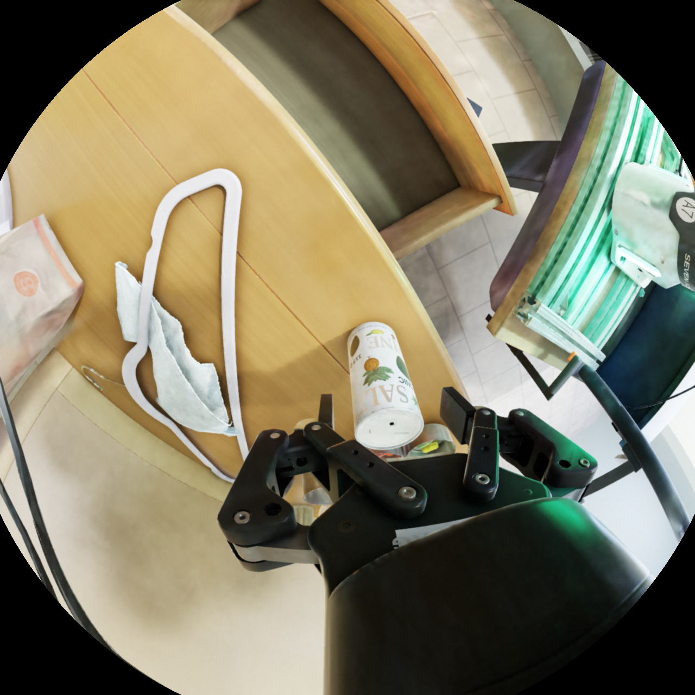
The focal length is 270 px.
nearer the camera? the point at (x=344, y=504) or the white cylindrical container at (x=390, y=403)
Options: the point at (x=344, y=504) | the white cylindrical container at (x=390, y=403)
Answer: the point at (x=344, y=504)
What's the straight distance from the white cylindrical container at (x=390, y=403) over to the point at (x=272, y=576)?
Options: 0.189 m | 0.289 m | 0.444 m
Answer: 0.444 m
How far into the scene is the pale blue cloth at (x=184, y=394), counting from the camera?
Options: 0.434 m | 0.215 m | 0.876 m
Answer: 0.215 m
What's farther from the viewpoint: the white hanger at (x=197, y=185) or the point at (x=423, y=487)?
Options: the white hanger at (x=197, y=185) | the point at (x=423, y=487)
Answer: the white hanger at (x=197, y=185)
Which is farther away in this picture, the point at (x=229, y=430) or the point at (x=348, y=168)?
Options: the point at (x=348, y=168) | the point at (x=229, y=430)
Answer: the point at (x=348, y=168)
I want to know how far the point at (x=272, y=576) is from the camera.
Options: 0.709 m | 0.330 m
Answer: 0.330 m
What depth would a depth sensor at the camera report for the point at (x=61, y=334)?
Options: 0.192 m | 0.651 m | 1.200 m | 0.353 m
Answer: 0.192 m
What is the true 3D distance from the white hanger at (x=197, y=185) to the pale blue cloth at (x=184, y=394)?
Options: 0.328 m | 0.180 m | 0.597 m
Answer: 0.180 m
